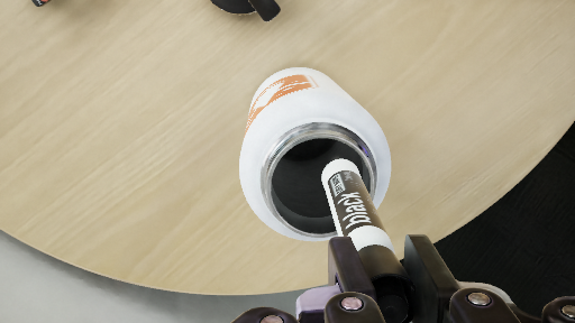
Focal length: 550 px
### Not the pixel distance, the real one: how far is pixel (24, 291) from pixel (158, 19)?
Roughly 27.5 centimetres in a straight line.

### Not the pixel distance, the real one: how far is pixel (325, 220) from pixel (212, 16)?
Roughly 25.3 centimetres in a straight line.

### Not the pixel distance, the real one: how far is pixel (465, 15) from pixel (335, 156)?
Roughly 17.5 centimetres in a straight line.

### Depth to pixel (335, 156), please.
47.7 centimetres from the camera.

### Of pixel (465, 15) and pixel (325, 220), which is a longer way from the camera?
Pixel (465, 15), it's more distant.

